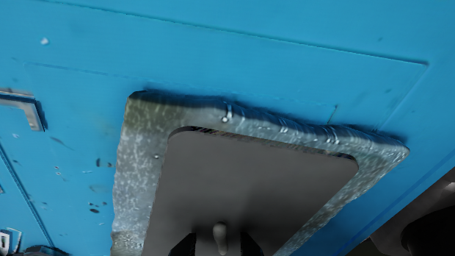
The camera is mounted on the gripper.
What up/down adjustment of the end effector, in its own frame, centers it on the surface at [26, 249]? down: 0.037 metres
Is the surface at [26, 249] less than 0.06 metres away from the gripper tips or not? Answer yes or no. no
